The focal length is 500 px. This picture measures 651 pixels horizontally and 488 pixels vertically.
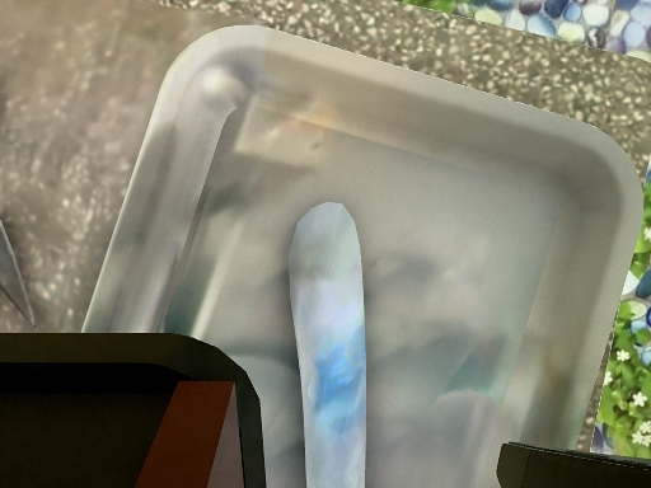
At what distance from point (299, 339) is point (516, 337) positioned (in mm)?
95

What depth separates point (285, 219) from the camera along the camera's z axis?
0.716ft

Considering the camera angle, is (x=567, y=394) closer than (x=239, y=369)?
No

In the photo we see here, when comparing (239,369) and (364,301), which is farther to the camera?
(364,301)

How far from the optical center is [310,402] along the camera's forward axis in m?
0.202

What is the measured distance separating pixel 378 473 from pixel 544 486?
11.7 centimetres

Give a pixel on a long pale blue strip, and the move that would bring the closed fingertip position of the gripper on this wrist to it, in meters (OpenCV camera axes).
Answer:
(340, 345), offset (0.002, -0.011, 0.068)

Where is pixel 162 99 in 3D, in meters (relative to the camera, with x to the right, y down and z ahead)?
(-0.065, -0.057, 0.196)

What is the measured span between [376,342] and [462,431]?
0.053 m

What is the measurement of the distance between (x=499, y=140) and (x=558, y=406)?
11.1 cm

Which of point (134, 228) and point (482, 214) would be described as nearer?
point (134, 228)

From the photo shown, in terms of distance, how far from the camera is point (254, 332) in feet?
0.710

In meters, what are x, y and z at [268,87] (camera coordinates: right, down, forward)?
(-0.025, -0.068, 0.216)

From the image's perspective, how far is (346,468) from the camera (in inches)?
7.86

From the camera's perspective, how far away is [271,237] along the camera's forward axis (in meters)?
0.218

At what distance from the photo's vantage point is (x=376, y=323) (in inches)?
8.52

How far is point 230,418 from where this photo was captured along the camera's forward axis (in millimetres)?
23

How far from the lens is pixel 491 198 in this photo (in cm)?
21.8
